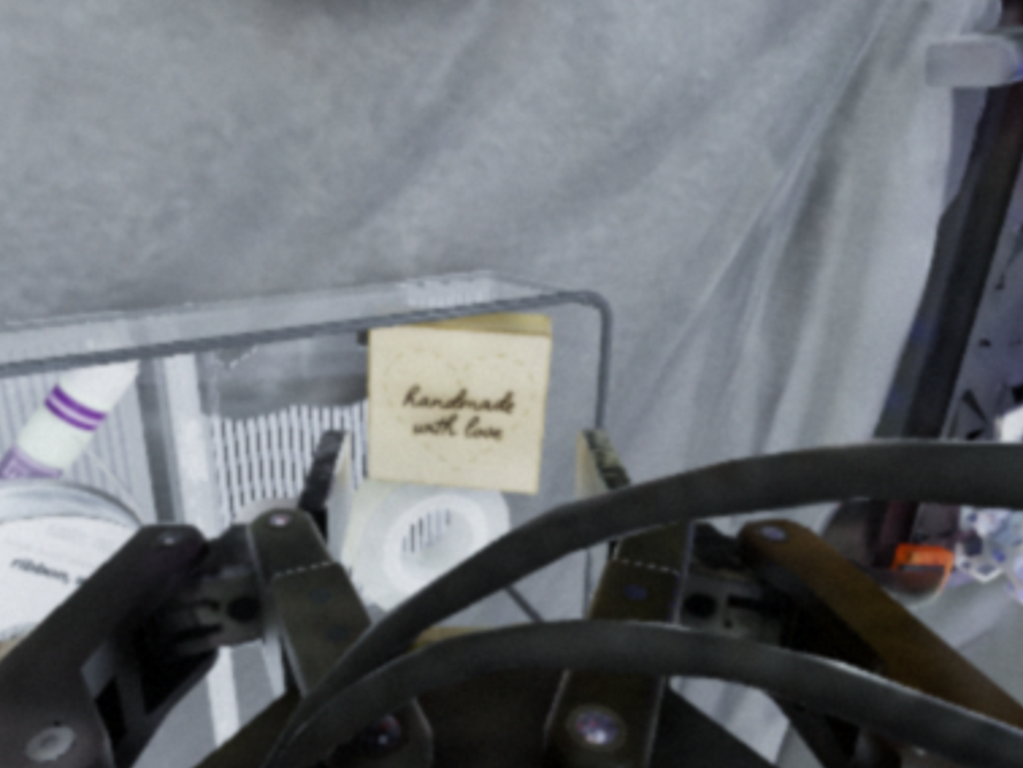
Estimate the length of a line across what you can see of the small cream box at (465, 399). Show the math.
True span ~ 5.1 cm
Endpoints: (368, 392), (546, 405)
Span in the image = sqrt((546 - 368)**2 + (405 - 392)**2) = 178 px
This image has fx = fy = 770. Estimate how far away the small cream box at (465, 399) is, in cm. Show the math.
Depth = focal length * true span / span in the image = 770 * 5.1 / 178 = 22.1 cm
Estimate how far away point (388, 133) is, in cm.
21.9
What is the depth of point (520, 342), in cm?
21.1
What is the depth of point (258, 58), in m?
0.202
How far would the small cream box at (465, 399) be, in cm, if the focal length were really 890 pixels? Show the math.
Depth = focal length * true span / span in the image = 890 * 5.1 / 178 = 25.5 cm
